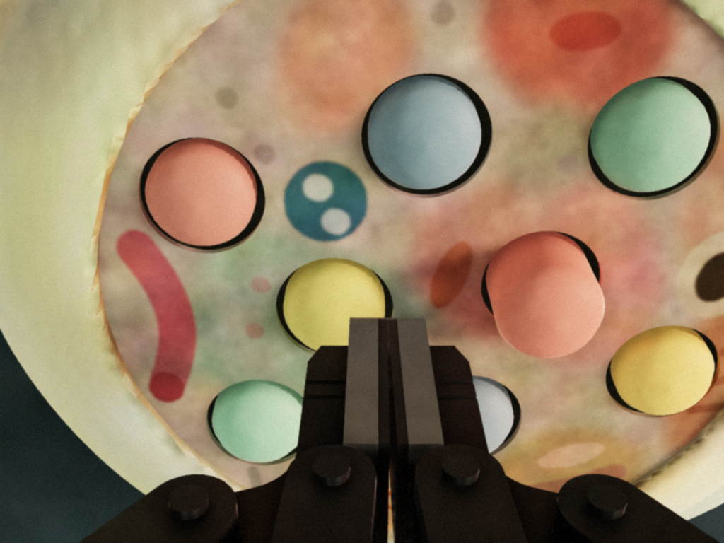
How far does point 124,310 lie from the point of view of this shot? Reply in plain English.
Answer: From the viewpoint of this photo, point 124,310 is 175 millimetres away.
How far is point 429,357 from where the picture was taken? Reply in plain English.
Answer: The camera sees point 429,357 at a depth of 140 millimetres.
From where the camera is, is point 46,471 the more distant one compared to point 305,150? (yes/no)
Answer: Yes.
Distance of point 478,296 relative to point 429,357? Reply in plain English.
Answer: A straight line from point 429,357 to point 478,296 would be 36 millimetres long.
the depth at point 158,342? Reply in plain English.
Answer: The camera's distance to point 158,342 comes out to 179 millimetres.
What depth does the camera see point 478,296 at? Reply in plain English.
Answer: The camera sees point 478,296 at a depth of 173 millimetres.
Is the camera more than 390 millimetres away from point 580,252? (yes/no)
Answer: No.
